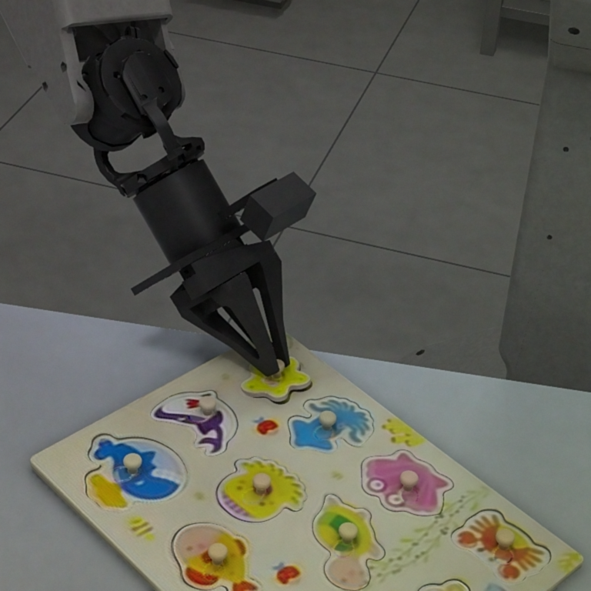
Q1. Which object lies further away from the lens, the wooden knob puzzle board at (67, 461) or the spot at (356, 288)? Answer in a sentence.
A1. I'd go with the spot at (356, 288).

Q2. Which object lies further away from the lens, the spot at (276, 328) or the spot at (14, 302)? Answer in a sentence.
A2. I'd go with the spot at (14, 302).

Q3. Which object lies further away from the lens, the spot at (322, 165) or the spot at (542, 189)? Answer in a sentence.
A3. I'd go with the spot at (322, 165).

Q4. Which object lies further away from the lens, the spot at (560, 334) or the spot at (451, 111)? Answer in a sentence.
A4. I'd go with the spot at (451, 111).

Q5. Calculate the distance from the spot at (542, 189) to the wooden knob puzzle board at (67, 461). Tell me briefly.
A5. 0.39 meters or so.

